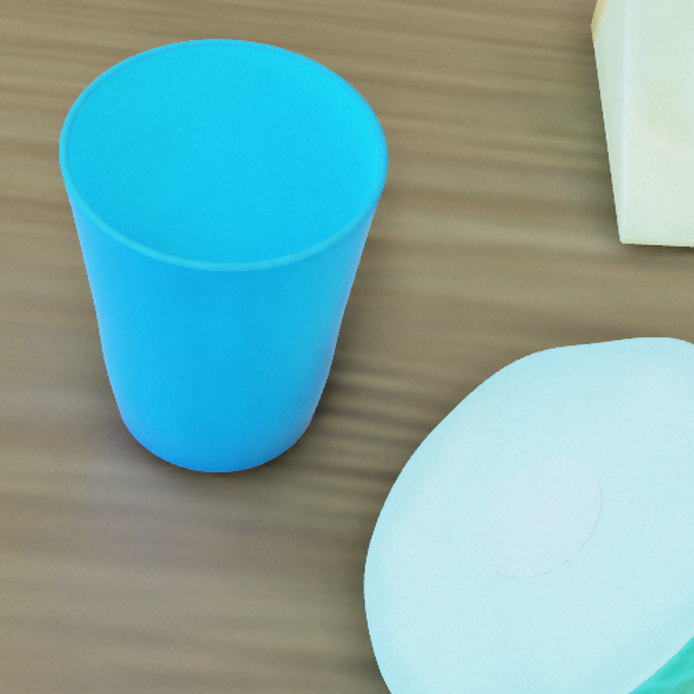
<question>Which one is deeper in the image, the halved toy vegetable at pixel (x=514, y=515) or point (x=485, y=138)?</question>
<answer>Point (x=485, y=138).</answer>
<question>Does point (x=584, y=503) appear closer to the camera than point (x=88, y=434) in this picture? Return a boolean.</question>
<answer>True</answer>
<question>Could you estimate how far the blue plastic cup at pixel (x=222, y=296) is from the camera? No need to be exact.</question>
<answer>24 cm.</answer>
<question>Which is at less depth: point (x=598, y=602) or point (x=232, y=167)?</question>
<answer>Point (x=598, y=602).</answer>
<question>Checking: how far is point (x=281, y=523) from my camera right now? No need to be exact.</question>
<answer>27 cm.</answer>
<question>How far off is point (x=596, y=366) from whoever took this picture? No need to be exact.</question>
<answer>25 cm.</answer>
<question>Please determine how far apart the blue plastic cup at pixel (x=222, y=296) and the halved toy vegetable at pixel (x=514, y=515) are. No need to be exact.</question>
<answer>5 cm.</answer>
